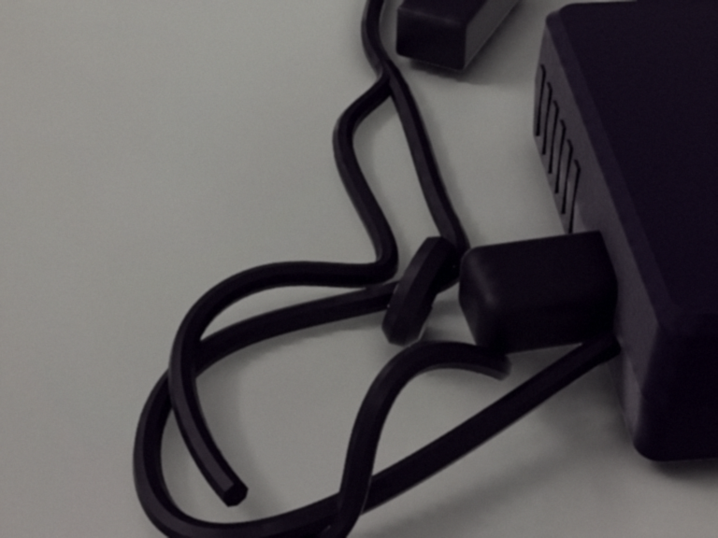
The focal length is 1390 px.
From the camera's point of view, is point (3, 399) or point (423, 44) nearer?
point (3, 399)

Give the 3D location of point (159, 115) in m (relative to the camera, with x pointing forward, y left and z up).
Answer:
(0.430, 0.062, 0.048)

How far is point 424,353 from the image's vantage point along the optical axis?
294 millimetres

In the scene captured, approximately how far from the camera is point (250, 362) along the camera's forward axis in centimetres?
34.9

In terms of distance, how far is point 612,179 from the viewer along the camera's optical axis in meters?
0.330

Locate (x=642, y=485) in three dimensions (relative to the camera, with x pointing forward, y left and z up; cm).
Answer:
(31.9, -6.5, -5.0)

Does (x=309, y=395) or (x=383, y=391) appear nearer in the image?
(x=383, y=391)

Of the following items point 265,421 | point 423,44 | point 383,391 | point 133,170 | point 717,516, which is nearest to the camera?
point 383,391

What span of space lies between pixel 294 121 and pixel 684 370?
0.172 meters

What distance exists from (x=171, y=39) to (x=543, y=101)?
13.8 centimetres

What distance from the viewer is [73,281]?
0.372m

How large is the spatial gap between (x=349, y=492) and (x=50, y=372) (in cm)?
9.3

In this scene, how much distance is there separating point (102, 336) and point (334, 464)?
0.074 metres

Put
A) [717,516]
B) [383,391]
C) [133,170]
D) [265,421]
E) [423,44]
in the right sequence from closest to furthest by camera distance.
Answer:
1. [383,391]
2. [717,516]
3. [265,421]
4. [133,170]
5. [423,44]

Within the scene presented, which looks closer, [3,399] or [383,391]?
[383,391]

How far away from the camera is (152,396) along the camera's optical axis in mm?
331

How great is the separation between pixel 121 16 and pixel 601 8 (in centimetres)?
17.4

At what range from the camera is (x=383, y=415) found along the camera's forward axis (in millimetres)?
291

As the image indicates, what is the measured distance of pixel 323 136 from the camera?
0.422 m

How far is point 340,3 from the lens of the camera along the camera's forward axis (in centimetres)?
48.1

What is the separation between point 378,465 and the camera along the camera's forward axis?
1.061 feet

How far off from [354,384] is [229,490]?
2.08 inches

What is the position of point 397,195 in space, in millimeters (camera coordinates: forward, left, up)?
(400, -11, 21)
